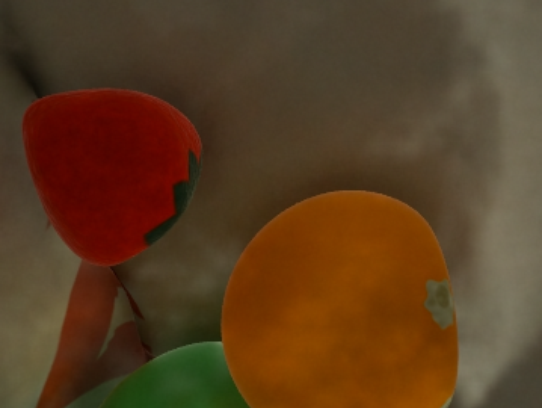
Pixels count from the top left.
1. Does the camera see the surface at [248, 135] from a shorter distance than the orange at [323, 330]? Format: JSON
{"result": false}
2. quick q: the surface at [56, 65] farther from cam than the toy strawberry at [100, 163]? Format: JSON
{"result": true}
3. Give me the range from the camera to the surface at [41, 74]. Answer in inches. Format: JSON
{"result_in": 6.0}
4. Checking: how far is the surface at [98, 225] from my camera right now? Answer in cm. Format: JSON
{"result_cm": 11.3}
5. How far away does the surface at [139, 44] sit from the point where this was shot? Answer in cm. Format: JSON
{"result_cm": 14.5}
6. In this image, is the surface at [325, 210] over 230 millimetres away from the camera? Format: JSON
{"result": false}
